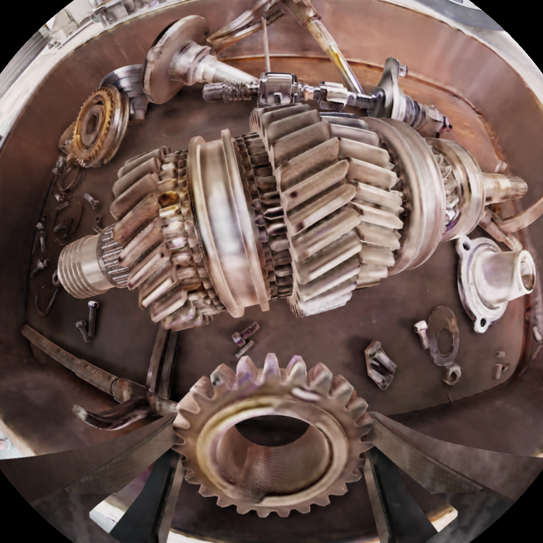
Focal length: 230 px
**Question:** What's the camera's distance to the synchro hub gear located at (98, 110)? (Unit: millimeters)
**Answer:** 145

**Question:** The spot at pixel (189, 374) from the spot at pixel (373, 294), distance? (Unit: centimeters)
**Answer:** 14.8

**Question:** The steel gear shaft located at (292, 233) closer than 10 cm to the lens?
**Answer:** yes

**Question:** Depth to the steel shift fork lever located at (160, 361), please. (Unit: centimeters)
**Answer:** 14.1

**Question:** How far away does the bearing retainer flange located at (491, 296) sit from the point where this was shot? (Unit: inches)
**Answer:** 4.9

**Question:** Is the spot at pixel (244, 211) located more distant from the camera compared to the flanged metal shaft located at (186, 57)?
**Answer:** no

